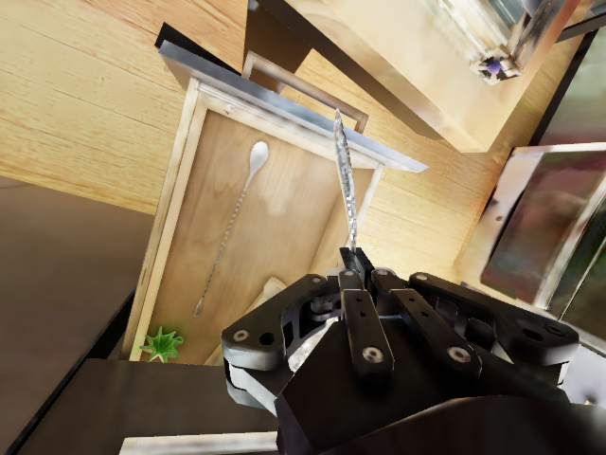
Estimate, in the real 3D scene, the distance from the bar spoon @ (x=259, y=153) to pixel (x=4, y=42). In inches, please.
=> 37.1 inches
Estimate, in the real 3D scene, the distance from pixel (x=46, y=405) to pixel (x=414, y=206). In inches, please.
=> 51.9 inches
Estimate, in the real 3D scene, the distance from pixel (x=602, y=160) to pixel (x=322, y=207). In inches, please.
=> 48.7 inches
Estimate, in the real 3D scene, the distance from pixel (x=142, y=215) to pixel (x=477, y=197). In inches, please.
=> 63.4 inches
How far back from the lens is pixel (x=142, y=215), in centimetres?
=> 75.1 centimetres
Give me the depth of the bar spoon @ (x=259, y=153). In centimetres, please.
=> 36.4 centimetres
